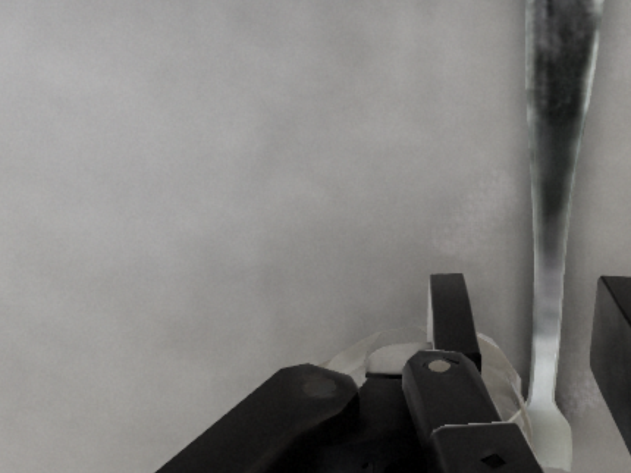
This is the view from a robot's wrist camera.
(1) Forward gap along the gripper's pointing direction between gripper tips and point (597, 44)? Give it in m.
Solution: Estimated 0.039 m.
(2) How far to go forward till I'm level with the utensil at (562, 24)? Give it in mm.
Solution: Approx. 38 mm.
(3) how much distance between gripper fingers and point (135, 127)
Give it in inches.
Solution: Close to 4.1 in.
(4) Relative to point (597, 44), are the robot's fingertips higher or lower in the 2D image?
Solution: The robot's fingertips are lower in the 2D image.
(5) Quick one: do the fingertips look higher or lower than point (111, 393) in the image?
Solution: In the image, the fingertips appear higher than point (111, 393).
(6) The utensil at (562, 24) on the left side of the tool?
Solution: no
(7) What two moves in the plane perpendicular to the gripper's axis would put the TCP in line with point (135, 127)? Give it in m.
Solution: The gripper should go 0.092 m to the left and 0.031 m up.
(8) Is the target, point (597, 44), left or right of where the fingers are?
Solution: I'm going with right.
